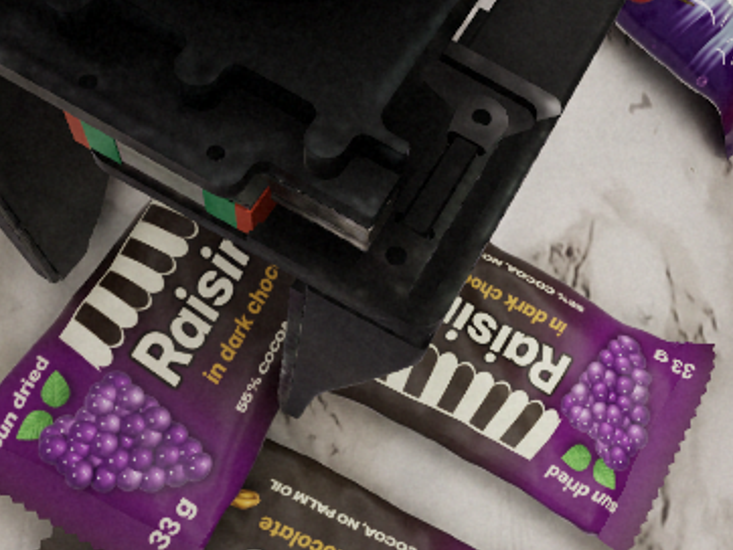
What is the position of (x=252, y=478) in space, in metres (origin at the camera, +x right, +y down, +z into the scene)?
(-0.027, 0.049, 0.199)

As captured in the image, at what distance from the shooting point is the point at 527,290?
0.222 m

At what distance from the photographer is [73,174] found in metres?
0.195

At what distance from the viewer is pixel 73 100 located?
0.121 m

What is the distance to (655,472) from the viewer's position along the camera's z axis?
0.705 feet

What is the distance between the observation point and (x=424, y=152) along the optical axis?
0.453 ft

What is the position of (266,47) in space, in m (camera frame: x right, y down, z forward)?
(-0.013, -0.031, 0.120)

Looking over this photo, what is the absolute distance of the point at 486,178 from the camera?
137 millimetres

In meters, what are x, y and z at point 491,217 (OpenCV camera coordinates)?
(0.020, -0.009, 0.131)

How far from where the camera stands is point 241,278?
0.205m

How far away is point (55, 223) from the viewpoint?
7.78 inches

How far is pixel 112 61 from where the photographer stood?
0.124m
